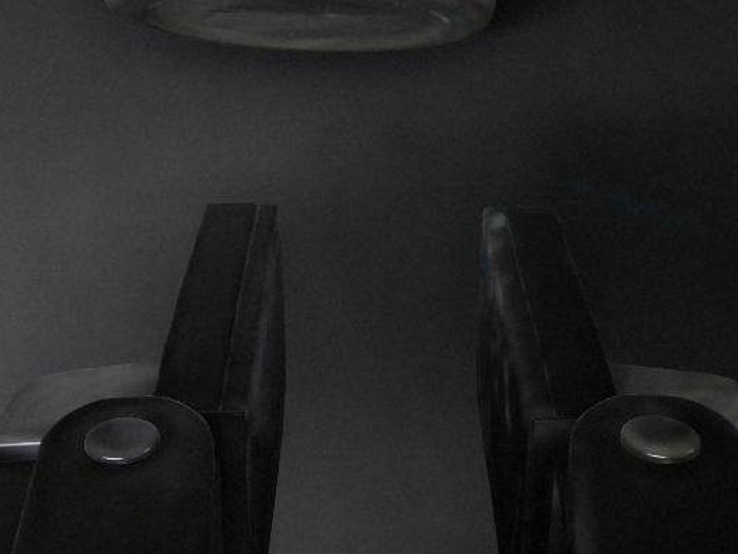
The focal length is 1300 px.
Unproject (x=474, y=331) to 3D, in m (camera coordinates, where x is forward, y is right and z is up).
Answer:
(0.192, 0.015, -0.008)

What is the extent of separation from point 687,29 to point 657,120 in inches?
0.56

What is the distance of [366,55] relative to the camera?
0.191 meters

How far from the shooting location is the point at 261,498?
10.3 centimetres

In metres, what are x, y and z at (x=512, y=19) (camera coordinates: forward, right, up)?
(0.191, 0.021, 0.038)

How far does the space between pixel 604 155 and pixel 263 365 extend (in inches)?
3.92

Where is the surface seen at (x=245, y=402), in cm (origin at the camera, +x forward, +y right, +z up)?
(9.3, -0.9, -0.9)

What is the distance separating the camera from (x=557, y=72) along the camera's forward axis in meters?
0.191

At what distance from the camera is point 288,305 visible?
192mm

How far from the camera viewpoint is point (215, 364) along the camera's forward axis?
0.317ft

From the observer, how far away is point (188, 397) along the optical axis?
0.093m

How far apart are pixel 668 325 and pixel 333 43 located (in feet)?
0.209

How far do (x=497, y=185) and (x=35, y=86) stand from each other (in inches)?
2.76

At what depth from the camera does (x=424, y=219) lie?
192mm

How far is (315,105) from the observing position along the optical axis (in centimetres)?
19.2

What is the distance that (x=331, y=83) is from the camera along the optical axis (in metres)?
0.192
